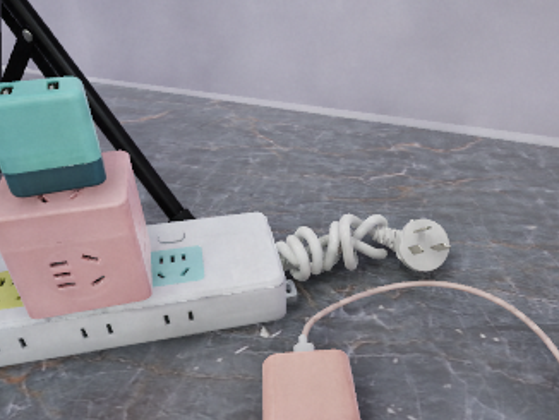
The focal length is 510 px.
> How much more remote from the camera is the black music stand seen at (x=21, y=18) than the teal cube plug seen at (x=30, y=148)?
About 96 millimeters.
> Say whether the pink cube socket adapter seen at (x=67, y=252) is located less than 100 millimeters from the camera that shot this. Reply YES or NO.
NO.
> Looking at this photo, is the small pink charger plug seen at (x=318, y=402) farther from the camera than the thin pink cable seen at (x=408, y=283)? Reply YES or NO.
NO.
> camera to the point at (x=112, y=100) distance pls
About 627 millimeters.
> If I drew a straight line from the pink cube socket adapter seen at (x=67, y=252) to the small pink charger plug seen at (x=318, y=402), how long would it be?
About 134 millimeters.
